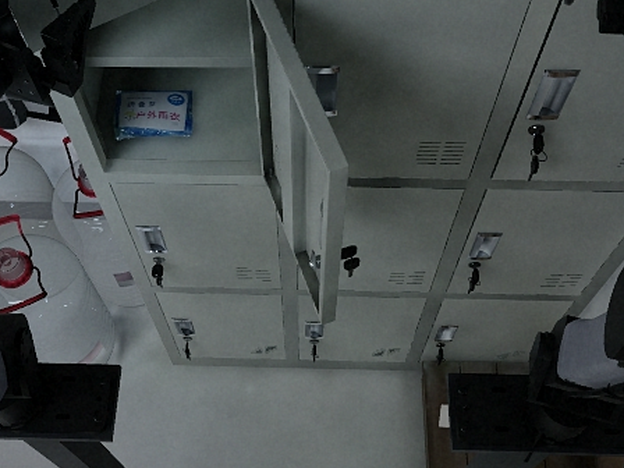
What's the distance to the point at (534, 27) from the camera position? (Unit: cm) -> ~95.5 cm.
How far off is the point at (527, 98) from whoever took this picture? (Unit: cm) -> ~107.7 cm.
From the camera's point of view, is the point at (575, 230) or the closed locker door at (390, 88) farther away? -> The point at (575, 230).
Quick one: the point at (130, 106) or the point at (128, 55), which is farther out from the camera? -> The point at (130, 106).
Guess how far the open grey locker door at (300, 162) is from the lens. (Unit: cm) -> ~98.4 cm.
